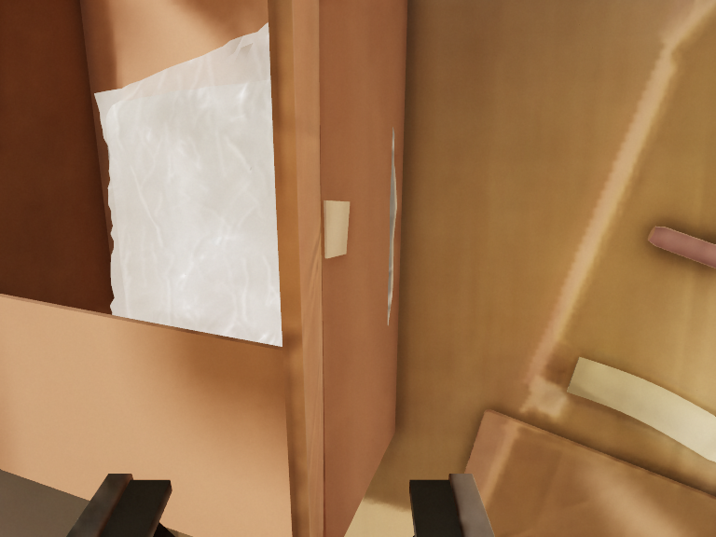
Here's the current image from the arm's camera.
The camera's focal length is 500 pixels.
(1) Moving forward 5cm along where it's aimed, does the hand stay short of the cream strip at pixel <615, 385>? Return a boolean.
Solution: true
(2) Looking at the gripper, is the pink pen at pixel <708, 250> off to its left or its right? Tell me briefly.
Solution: Right, no doubt.
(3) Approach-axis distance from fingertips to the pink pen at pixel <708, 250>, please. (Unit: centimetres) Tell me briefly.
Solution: 11.6cm ahead.
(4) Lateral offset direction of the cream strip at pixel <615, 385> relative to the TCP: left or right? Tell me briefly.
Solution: Should be right.
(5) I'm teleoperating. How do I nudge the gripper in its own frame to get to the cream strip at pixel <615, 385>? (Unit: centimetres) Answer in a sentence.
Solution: Go 13.3cm right, 5.9cm down and 12.0cm forward.
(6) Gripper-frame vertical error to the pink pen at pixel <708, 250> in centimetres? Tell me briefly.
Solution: 1.0cm up.
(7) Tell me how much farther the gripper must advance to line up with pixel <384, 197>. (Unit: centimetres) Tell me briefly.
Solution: 14.0cm forward.
